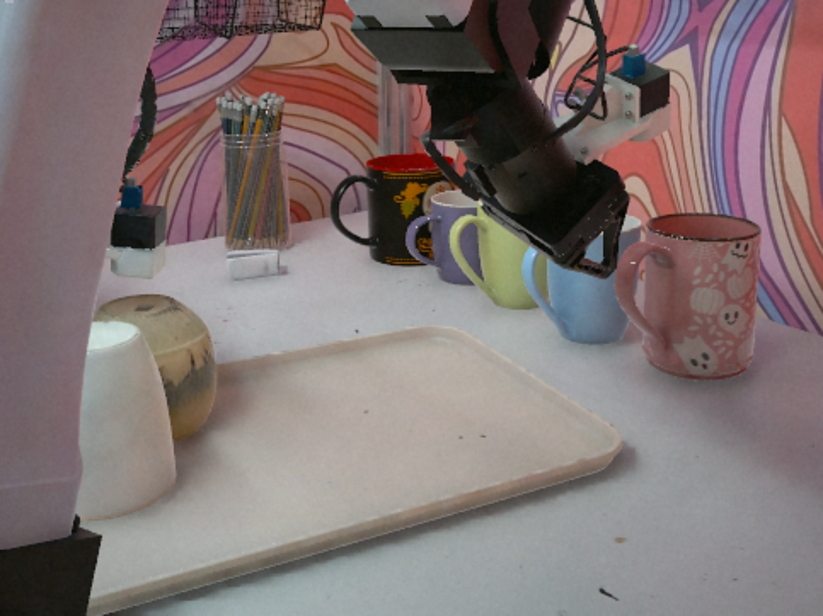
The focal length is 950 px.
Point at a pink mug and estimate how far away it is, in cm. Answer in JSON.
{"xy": [677, 254], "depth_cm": 73.0}
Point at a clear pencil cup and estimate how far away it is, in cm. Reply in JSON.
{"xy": [261, 186], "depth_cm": 112.4}
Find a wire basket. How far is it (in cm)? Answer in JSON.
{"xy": [309, 28], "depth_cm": 118.3}
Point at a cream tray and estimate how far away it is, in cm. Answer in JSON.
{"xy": [420, 395], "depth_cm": 72.9}
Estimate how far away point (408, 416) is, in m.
0.69
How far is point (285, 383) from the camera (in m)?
0.76
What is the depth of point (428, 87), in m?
0.57
